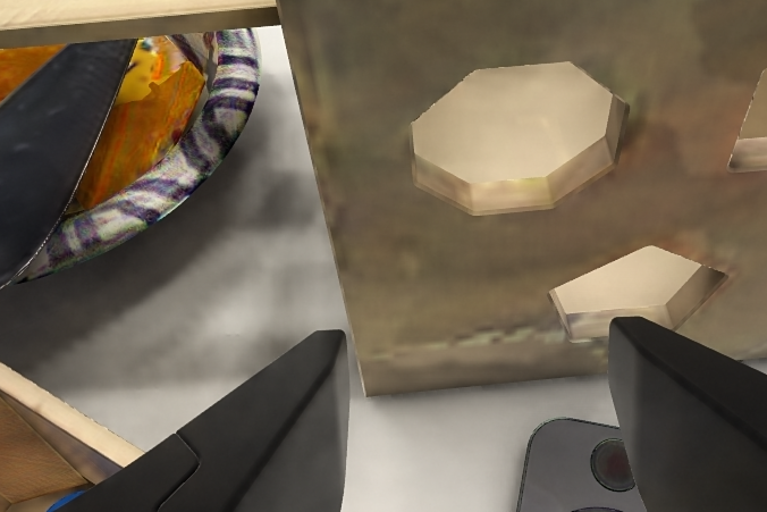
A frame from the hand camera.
[request] With 300 millimeters more along my pointing direction, would I still be short of the spatula at [55, 109]?
(a) Yes
(b) No
[reply] (b) No
[request] Sideways move to line up with the spatula at [55, 109], please.
(a) right: 117 millimeters
(b) left: 117 millimeters
[reply] (b) left: 117 millimeters
[request] Forward gap along the tool axis between gripper tips and the point at [35, 329]?
(a) 570 millimeters
(b) 207 millimeters
(c) 343 millimeters
(d) 125 millimeters
[reply] (d) 125 millimeters
[request] Is the point at [35, 329] found on the right side of the jaws from the camera's view?
(a) Yes
(b) No
[reply] (b) No
[request] How far is the spatula at [55, 109] from the tool's pointing line, up or down, in the wrist camera image in millimetres?
[reply] up: 7 millimeters
